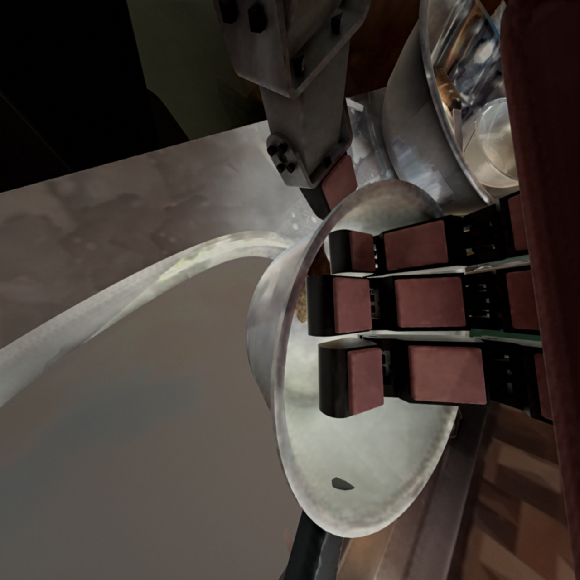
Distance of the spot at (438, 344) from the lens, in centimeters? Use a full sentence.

Along the camera's viewing axis, the spot at (438, 344) is 8.2 centimeters out.

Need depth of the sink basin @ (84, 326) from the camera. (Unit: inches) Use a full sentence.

Seen from the camera, the sink basin @ (84, 326) lies at a depth of 5.2 inches.

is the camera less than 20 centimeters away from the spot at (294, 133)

yep

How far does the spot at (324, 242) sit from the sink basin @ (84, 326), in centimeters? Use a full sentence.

The actual distance between the sink basin @ (84, 326) and the spot at (324, 242) is close to 19.7 centimeters.

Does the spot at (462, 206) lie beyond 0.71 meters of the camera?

nope

